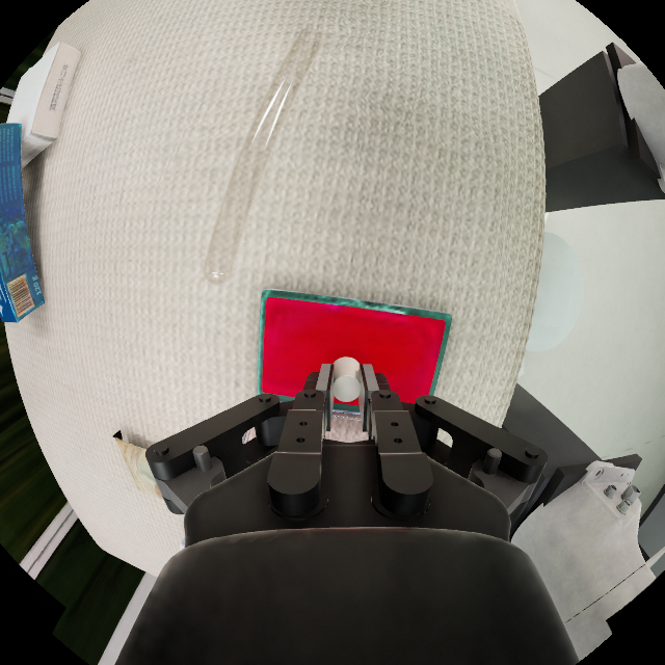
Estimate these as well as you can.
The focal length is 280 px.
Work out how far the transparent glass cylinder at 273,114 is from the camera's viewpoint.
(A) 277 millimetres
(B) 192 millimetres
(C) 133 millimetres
C
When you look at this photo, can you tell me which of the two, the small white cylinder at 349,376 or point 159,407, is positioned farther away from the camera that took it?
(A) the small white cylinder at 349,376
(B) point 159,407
B
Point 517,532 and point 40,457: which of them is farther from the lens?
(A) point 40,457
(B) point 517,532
A
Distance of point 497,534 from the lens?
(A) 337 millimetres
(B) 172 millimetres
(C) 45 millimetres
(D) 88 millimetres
C
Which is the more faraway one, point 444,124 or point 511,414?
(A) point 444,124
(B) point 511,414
B
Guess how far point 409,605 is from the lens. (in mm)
17 millimetres
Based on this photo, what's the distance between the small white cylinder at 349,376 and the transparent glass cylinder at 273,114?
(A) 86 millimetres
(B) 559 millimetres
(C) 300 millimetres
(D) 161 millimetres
D
